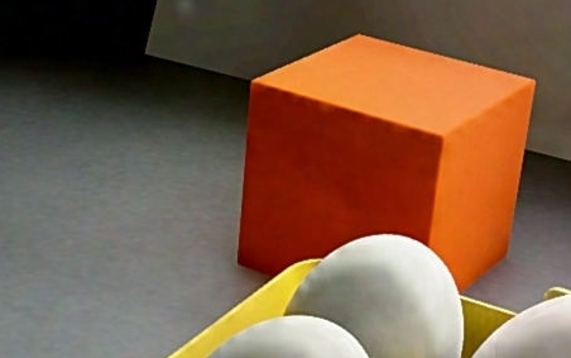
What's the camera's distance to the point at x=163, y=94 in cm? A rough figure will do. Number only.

53

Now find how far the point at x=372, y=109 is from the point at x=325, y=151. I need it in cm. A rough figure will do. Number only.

2

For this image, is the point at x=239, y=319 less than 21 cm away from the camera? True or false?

false

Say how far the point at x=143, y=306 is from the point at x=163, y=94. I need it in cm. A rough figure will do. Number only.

17

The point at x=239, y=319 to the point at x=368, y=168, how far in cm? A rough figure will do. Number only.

8

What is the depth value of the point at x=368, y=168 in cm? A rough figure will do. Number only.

37

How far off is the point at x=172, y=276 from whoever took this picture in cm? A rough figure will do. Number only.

40

